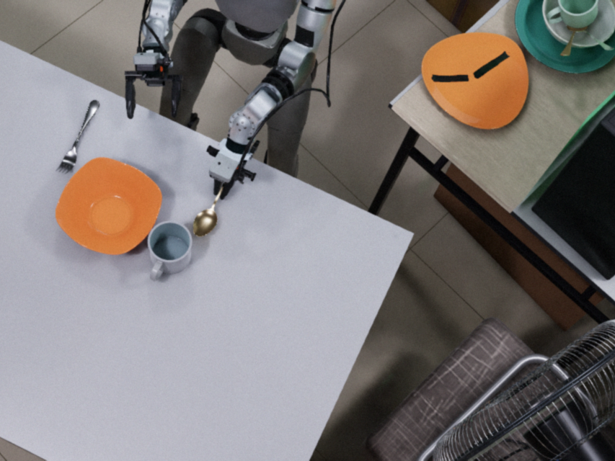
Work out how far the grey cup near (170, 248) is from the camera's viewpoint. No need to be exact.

2.2 meters.

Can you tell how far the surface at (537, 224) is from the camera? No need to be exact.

2.3 meters.

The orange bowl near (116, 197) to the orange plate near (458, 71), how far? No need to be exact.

0.8 meters.

